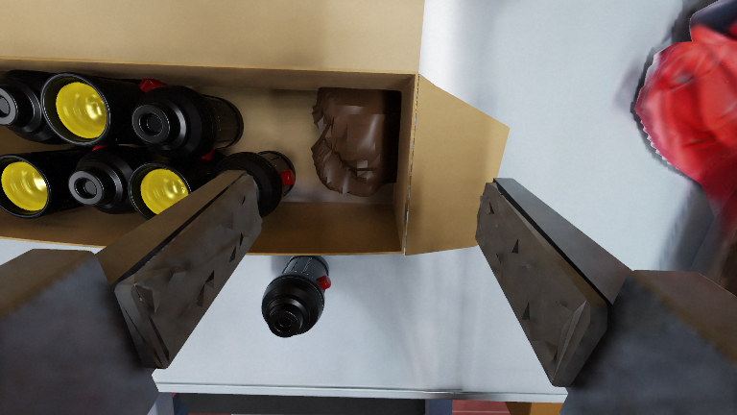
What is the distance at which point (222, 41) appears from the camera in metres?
0.12

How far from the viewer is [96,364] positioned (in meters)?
0.03

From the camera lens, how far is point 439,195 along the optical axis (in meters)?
0.13

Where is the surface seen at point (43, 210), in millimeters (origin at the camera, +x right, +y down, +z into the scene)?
(-170, 2, 158)

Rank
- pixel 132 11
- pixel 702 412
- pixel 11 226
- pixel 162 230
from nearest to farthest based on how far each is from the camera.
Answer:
1. pixel 702 412
2. pixel 162 230
3. pixel 132 11
4. pixel 11 226

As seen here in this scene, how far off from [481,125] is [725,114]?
0.547 ft

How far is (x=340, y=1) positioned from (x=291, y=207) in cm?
13.2

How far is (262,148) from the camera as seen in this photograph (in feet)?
0.70

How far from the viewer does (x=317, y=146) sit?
197mm

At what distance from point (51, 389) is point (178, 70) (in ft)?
0.47

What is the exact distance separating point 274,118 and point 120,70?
84 millimetres

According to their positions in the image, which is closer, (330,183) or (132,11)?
(132,11)

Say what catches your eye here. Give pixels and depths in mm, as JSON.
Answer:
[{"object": "brown packing paper", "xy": [364, 141], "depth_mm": 179}, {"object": "small black flashlight", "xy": [290, 309], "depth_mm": 176}]

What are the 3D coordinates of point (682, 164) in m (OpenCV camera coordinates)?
(0.209, -0.028, 0.201)

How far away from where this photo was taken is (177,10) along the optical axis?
0.374 feet

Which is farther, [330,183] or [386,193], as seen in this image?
[386,193]

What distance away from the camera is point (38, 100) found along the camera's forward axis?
15.1 cm

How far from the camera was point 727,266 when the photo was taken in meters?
0.21
